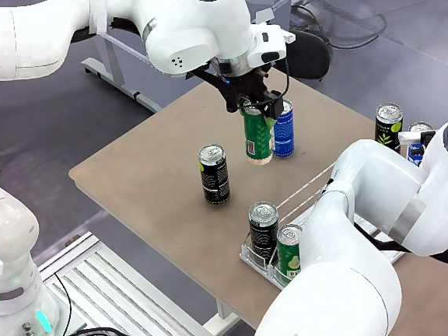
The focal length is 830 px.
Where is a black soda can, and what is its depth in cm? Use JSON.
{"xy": [260, 217], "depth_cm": 154.9}
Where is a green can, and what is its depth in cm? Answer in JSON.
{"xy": [253, 124], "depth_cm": 154.7}
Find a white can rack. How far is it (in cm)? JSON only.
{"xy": [268, 271], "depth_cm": 160.2}
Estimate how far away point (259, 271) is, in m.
1.629
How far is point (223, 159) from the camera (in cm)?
169.6
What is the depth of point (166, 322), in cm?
174.2
